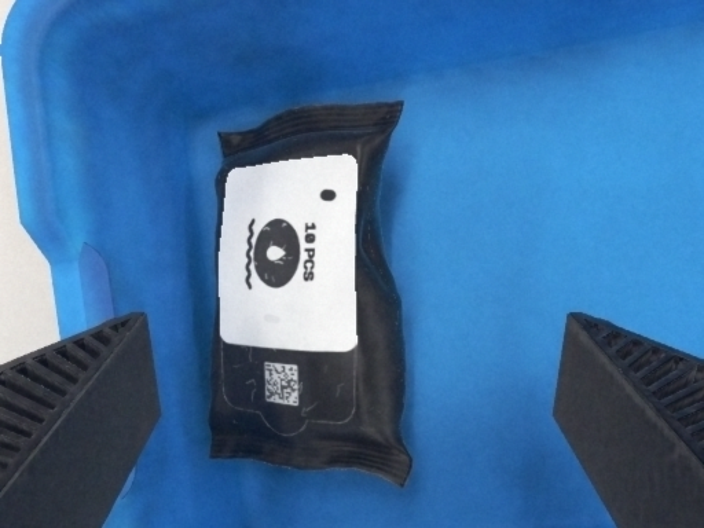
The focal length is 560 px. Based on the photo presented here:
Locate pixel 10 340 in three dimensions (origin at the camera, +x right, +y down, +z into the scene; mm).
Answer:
(-148, 33, 240)

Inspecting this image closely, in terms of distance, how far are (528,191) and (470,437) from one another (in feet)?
0.332

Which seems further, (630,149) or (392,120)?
(630,149)

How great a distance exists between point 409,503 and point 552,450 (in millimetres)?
61

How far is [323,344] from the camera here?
0.183m

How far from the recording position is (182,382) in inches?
7.87

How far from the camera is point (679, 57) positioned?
0.220 metres

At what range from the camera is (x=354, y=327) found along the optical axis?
0.599 ft

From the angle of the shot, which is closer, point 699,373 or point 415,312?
point 699,373

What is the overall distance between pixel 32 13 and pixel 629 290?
22.5 centimetres

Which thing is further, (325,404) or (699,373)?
(325,404)

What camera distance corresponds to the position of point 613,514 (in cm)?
9.6

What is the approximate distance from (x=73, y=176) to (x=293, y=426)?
4.17 inches

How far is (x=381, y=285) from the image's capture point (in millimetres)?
190

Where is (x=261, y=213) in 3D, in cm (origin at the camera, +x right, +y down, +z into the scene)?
(-3.1, -1.7, 19.2)

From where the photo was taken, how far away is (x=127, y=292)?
0.182 metres

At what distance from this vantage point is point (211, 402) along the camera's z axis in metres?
0.208
